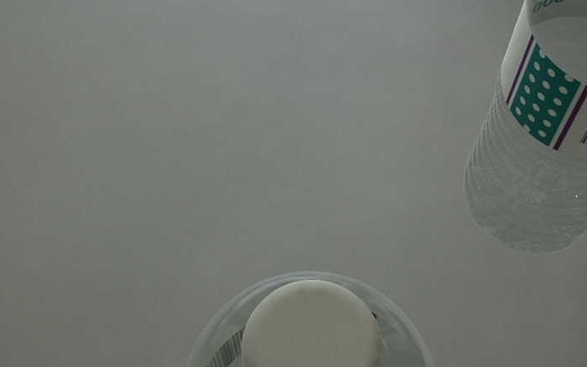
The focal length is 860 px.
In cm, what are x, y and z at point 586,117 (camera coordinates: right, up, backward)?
(9.6, 2.2, -27.8)

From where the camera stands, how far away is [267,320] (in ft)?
0.553

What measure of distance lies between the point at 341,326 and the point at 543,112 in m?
0.152

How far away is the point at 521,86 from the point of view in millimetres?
294

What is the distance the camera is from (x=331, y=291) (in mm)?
171

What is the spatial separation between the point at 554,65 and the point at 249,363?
0.511ft

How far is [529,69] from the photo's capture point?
0.284m

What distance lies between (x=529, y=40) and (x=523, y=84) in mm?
20

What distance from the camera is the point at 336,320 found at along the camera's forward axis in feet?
0.553

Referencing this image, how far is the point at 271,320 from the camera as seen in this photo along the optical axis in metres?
0.169

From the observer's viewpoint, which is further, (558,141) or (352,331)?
(558,141)

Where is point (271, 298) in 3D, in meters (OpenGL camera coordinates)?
(-0.004, -0.023, -0.171)

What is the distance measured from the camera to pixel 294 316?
6.65 inches

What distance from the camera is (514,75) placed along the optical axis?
0.297m

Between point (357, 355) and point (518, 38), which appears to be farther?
point (518, 38)

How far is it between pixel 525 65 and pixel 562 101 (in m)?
0.018

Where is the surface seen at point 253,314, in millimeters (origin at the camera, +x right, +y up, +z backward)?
(-8, -26, -170)

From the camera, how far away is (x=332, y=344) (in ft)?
0.545

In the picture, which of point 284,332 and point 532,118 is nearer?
point 284,332
